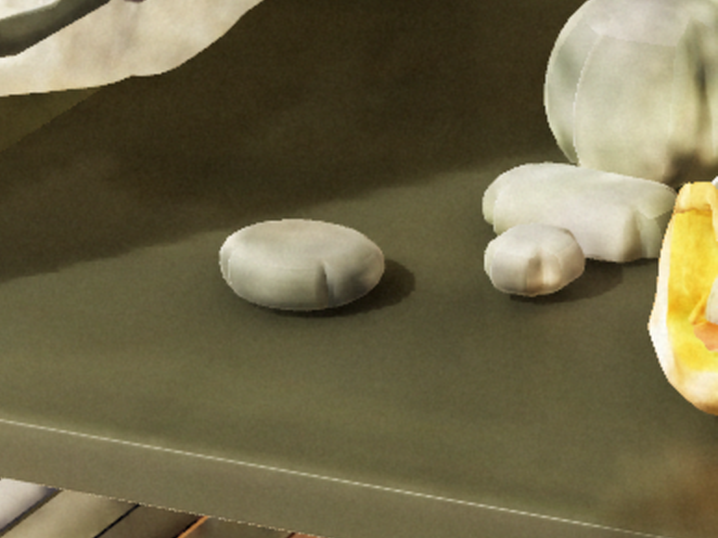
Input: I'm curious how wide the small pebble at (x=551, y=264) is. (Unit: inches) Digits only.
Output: 0.9
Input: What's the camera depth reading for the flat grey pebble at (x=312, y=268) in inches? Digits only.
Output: 42.1
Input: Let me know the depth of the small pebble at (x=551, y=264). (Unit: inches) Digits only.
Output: 41.8
